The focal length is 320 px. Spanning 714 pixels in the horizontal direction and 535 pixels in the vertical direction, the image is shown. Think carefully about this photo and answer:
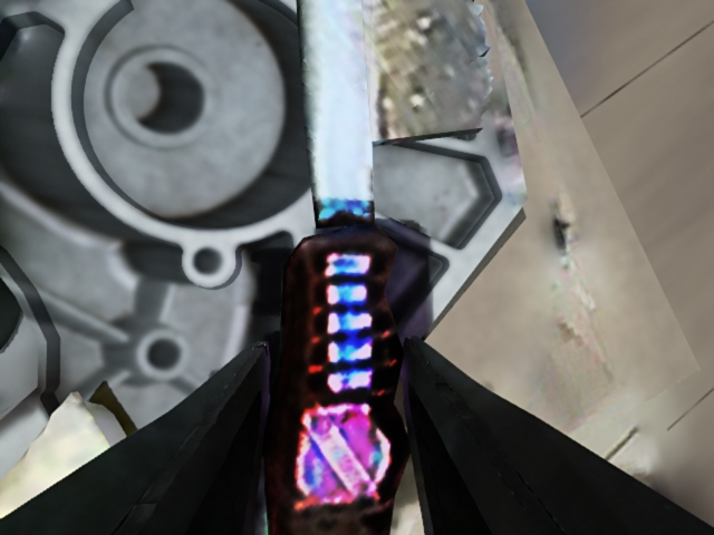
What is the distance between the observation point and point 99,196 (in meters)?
0.106

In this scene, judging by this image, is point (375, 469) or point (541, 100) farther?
point (541, 100)

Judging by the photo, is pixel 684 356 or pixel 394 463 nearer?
pixel 394 463

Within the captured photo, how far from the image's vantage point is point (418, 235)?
119 mm

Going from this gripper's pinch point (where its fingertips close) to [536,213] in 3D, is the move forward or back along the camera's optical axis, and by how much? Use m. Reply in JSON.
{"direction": "forward", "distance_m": 0.140}

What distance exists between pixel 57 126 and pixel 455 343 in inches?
9.26

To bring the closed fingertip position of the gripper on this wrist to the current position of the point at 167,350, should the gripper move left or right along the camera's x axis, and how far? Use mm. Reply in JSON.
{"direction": "left", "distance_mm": 60}

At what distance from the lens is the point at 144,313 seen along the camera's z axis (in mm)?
111

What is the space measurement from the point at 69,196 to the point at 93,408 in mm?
71

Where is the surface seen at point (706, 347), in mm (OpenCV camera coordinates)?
(622, 142, 564)

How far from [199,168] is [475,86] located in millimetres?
99

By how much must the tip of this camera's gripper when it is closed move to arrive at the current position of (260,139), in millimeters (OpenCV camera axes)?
(-29, -75, 17)

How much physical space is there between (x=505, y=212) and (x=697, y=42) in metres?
0.804

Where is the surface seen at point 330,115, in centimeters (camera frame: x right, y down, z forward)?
(-0.7, -4.1, 8.5)

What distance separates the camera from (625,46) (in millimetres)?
549

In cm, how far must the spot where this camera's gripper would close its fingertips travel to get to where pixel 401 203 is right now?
6.2

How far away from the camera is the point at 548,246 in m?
0.240

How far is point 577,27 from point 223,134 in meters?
0.698

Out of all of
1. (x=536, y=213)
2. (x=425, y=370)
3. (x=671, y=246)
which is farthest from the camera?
(x=671, y=246)

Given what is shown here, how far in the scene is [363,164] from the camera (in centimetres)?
8.7

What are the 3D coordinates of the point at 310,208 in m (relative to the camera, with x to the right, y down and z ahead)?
(-0.017, -0.021, 0.114)

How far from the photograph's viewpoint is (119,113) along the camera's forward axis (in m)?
0.111

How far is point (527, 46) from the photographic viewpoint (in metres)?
0.242

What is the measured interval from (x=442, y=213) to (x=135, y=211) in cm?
11.0

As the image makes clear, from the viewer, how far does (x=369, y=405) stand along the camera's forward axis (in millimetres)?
89

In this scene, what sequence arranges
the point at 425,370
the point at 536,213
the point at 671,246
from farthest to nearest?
the point at 671,246 → the point at 536,213 → the point at 425,370
